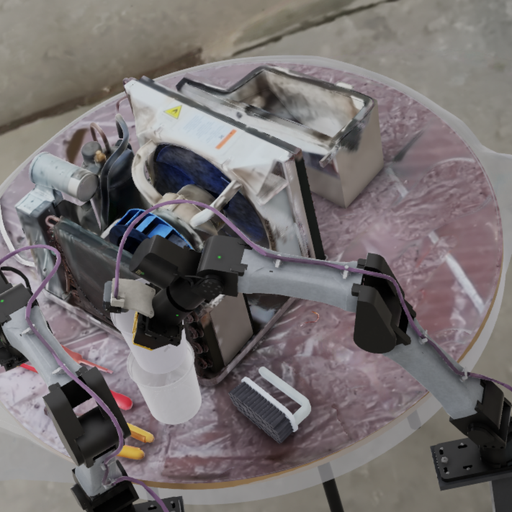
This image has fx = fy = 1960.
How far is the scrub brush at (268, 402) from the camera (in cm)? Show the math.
Physical size ≈ 8.7 cm
Opposite edges: (253, 423), (285, 382)
Size in pixels = √((285 − 253)² + (423 − 382)²) = 52 px
Depth = focal length × physical size / size in pixels = 1960 × 8.7 / 52 = 327.9 cm
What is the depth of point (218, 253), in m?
2.893
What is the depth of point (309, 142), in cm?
347.1
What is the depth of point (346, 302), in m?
2.867
